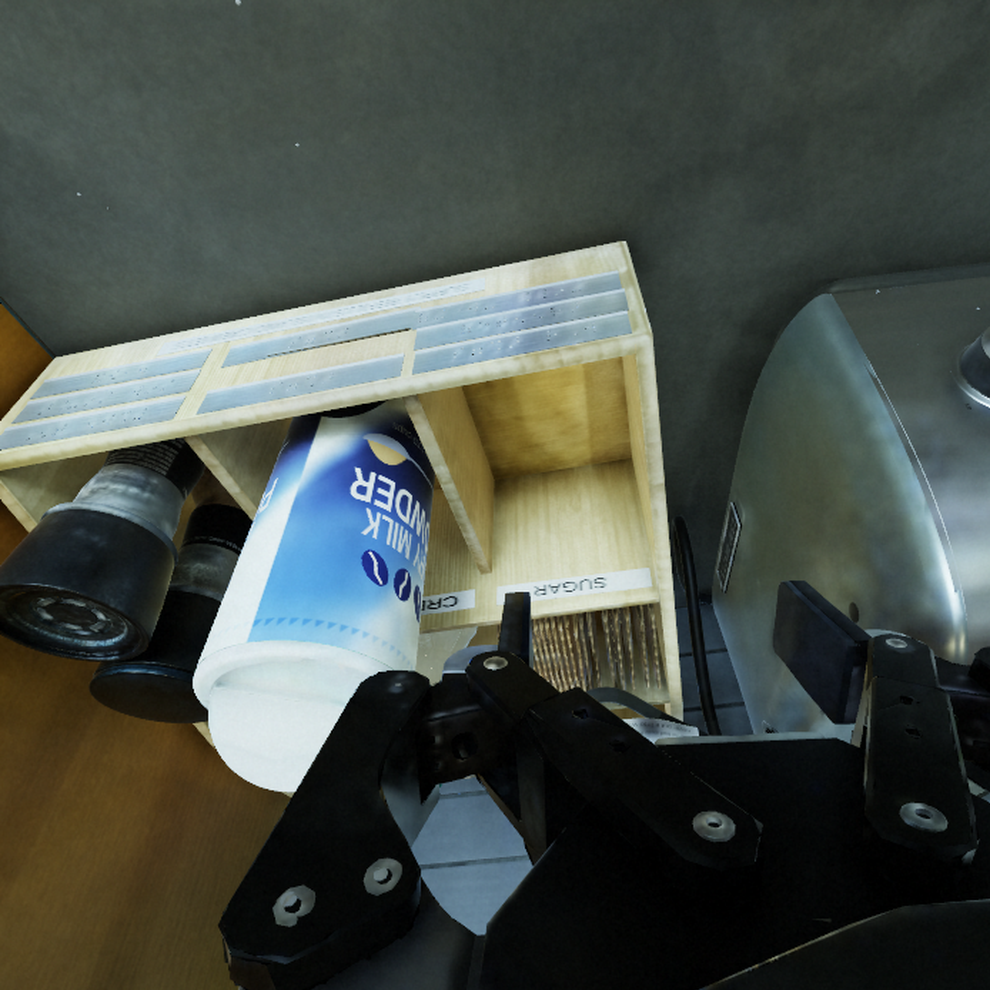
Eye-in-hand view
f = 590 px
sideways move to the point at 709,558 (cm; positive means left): -11
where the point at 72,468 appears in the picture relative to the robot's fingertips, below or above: above
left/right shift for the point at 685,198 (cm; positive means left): -4
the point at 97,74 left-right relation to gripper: left
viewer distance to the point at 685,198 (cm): 27
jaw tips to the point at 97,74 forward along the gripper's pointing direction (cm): 11
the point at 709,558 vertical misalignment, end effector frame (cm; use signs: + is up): -8
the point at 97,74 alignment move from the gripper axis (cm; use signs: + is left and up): (20, 17)
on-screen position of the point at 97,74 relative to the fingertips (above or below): above
